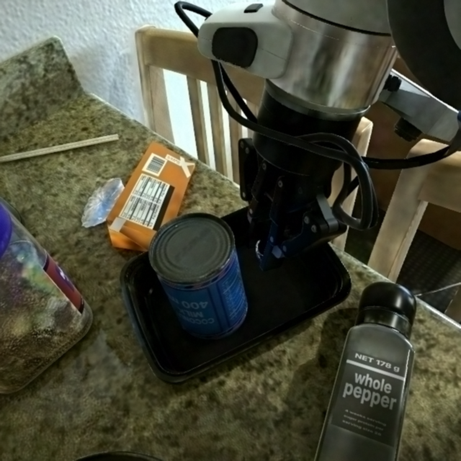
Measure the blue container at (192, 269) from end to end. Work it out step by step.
True size ≈ 13.0 cm
Edges: (176, 217), (233, 332)
Size in pixels = √((233 − 176)² + (332 − 217)²) = 128 px
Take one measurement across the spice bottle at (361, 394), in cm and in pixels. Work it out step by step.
True size ≈ 5.5 cm
Edges: (332, 390), (407, 402)
Size in pixels = √((407 − 332)² + (402 − 390)²) = 76 px
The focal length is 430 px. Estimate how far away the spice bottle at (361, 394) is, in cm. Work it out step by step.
Depth = focal length × true size ÷ size in pixels = 430 × 5.5 ÷ 76 = 31.1 cm
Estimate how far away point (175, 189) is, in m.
0.547
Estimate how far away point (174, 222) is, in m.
0.390
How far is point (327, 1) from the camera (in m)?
0.237
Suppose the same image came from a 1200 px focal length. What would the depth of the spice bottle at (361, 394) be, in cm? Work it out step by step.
Depth = focal length × true size ÷ size in pixels = 1200 × 5.5 ÷ 76 = 86.8 cm
